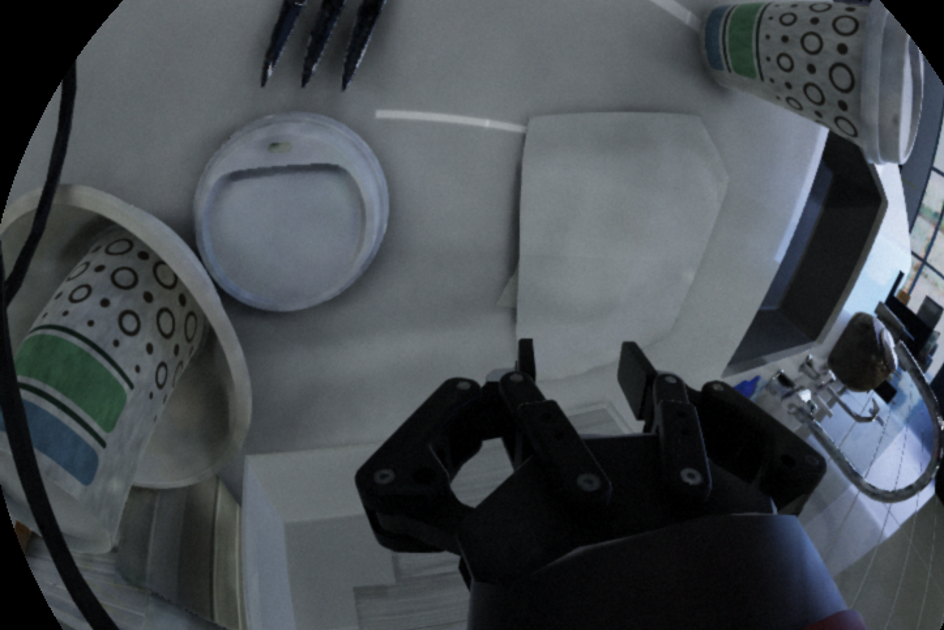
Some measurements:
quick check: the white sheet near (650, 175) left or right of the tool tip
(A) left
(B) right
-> B
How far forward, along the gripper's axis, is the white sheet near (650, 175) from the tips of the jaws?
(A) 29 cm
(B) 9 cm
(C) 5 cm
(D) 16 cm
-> C
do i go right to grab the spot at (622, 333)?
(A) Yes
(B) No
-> A
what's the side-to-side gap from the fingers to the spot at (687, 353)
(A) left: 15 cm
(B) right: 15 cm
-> B
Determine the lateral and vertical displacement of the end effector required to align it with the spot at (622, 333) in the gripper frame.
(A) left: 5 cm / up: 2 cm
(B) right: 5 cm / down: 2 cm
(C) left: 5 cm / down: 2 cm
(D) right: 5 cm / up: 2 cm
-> B
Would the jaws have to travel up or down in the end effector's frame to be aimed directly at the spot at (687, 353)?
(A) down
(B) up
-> A
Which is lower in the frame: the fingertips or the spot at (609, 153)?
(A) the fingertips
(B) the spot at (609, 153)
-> A
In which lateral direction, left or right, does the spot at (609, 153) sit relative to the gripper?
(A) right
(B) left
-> A
